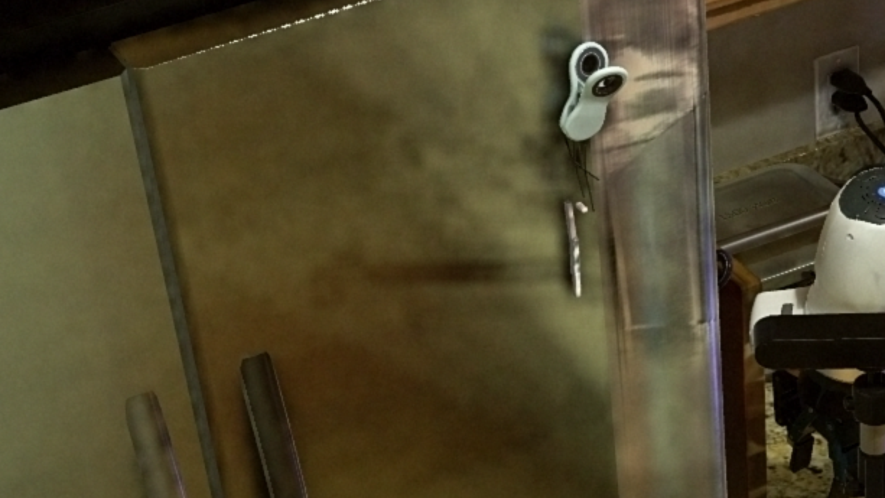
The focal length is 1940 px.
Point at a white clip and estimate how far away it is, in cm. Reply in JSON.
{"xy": [588, 98], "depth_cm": 142.6}
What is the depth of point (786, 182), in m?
2.410
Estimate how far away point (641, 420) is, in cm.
162.9
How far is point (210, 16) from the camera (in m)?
1.363
